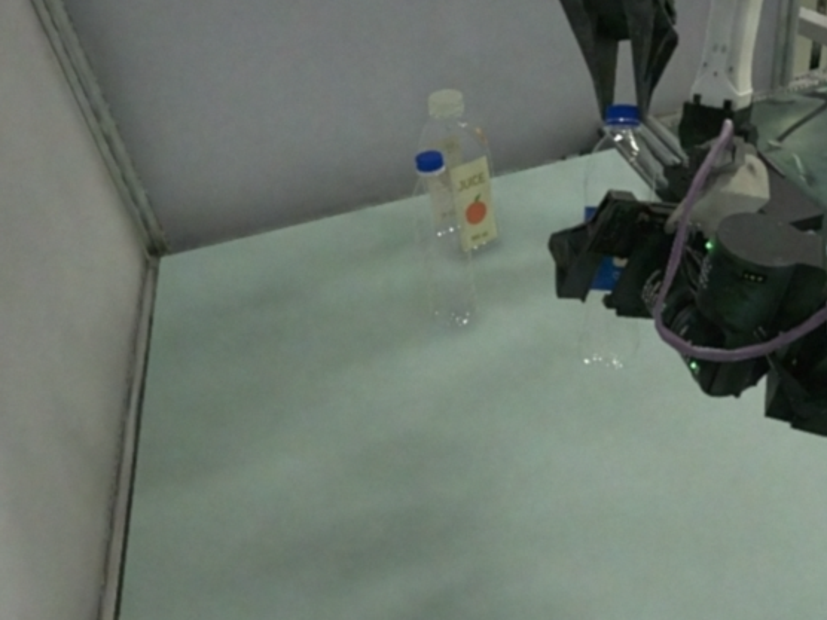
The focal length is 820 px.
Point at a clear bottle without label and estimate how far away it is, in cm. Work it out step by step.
Position in the image: (445, 250)
Endpoints: (418, 252), (469, 244)
Size in pixels = √((469 − 418)² + (252 − 244)²) = 52 px
Actual size ≈ 5.9 cm
Distance from the camera = focal length × actual size / size in pixels = 820 × 5.9 / 52 = 93.0 cm
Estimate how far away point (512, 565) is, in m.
0.719
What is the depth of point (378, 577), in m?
0.726
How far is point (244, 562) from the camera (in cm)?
75.7
